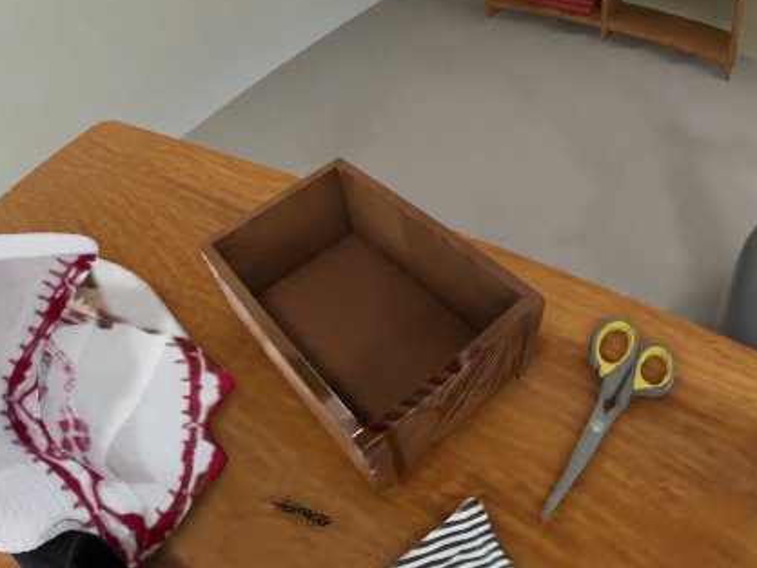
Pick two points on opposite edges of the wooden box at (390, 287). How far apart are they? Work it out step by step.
Actual size ≈ 13.9 cm
Endpoints: (283, 375), (456, 234)
Size in the image = √((456 − 283)² + (375 − 234)²) = 223 px
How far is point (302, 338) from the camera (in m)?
0.366
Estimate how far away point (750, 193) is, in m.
1.142
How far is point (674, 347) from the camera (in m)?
0.283
